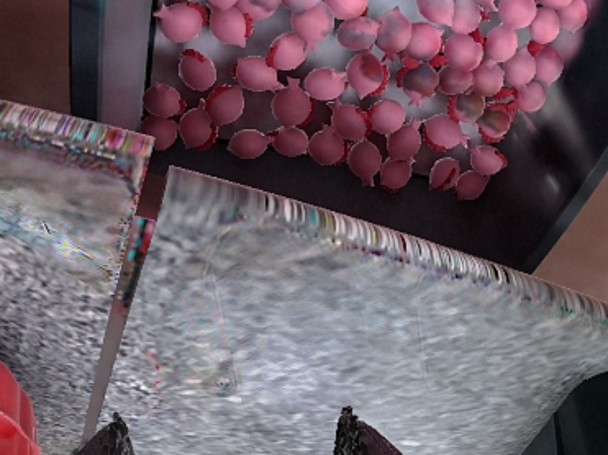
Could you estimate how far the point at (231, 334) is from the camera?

0.243 m.

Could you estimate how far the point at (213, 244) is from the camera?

0.199 m.

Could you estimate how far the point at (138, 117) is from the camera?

0.407 m.

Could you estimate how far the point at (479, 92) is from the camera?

0.393 m.

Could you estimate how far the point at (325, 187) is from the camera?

0.449 m.

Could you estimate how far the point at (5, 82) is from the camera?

0.857 m.

